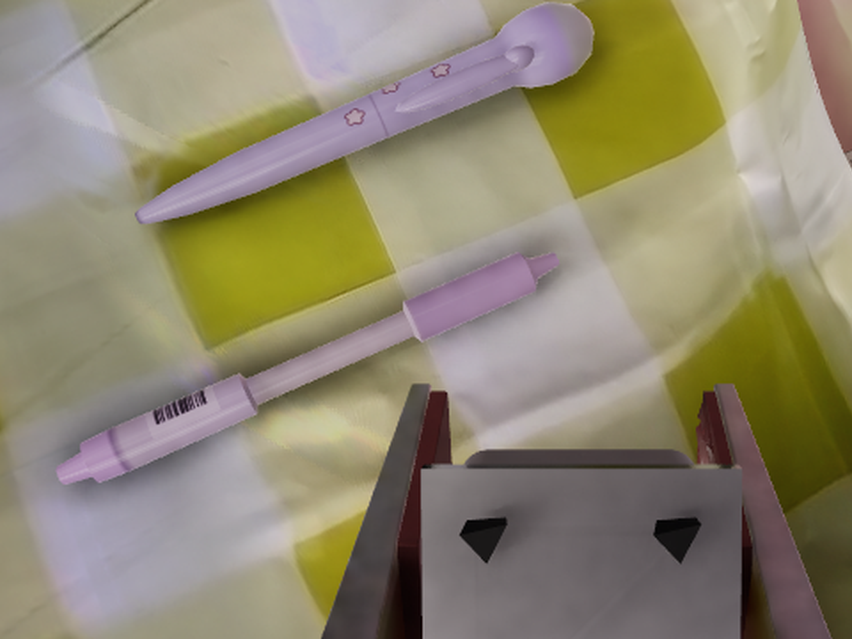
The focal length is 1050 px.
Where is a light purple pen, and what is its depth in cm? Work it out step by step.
Pixel: (455, 311)
Opposite edges: (58, 476), (559, 259)
Span in pixels = sqrt((559 - 58)^2 + (476 - 259)^2) = 546 px
Actual span ≈ 13.5 cm
Distance = focal length * actual span / span in pixels = 1050 * 13.5 / 546 = 26.0 cm
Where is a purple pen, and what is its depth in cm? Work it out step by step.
Pixel: (547, 55)
Opposite edges: (136, 219), (590, 24)
Span in pixels = sqrt((590 - 136)^2 + (219 - 24)^2) = 494 px
Actual span ≈ 13.0 cm
Distance = focal length * actual span / span in pixels = 1050 * 13.0 / 494 = 27.6 cm
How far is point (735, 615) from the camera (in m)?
0.089
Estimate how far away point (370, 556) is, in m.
0.144
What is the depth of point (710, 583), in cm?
8.9
